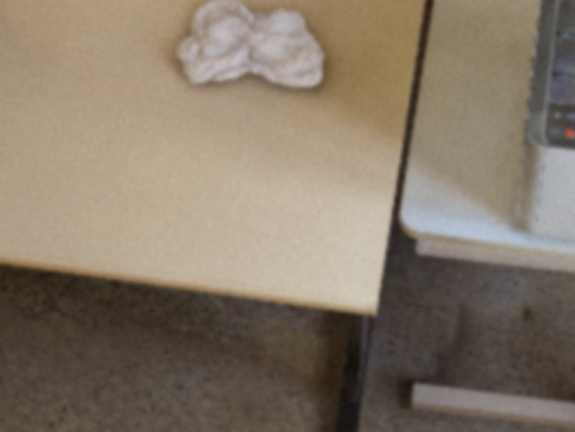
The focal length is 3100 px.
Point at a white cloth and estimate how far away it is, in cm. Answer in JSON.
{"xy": [284, 57], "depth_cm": 464.4}
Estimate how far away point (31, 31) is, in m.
4.654
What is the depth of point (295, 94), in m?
4.638
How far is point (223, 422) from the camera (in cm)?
515.7
